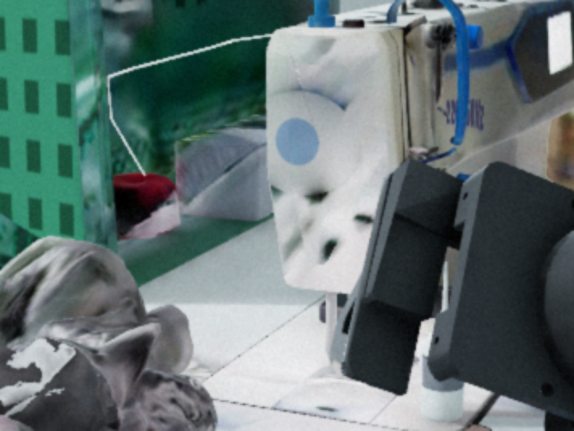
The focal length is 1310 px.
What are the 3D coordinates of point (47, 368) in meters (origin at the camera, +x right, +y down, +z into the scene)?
(-0.101, 0.065, 0.552)

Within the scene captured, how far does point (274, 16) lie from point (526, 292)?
3.605 feet

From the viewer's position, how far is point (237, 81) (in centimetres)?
147.5

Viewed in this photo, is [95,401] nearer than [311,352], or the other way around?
[95,401]

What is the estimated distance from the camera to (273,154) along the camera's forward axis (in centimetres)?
80.9

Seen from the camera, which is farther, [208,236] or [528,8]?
[208,236]

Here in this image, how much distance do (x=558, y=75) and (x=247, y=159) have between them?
0.330 m

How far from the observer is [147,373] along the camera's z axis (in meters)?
0.718

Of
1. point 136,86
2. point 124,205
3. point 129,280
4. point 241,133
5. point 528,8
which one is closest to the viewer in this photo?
point 129,280

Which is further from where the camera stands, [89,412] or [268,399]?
[268,399]

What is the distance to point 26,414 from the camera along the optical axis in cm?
53.3

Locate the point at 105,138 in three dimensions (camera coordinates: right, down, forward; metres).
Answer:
(-0.138, -0.059, 0.999)

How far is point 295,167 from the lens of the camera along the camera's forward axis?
804 mm

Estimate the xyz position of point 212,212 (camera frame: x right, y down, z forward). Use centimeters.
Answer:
(-7.4, -0.3, 129.1)

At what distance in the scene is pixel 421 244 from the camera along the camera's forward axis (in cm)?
39.0

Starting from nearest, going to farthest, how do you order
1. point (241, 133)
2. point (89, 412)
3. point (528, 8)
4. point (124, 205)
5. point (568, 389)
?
point (568, 389) → point (89, 412) → point (528, 8) → point (124, 205) → point (241, 133)

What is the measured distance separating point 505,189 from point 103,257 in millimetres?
448

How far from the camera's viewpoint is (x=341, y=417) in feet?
2.605

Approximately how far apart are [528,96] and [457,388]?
0.303 meters

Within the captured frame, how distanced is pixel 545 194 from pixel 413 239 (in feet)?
0.131

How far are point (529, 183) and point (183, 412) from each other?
37.3 cm

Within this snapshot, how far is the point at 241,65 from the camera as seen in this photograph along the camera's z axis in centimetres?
146.9

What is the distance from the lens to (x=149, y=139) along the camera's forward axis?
1.517m
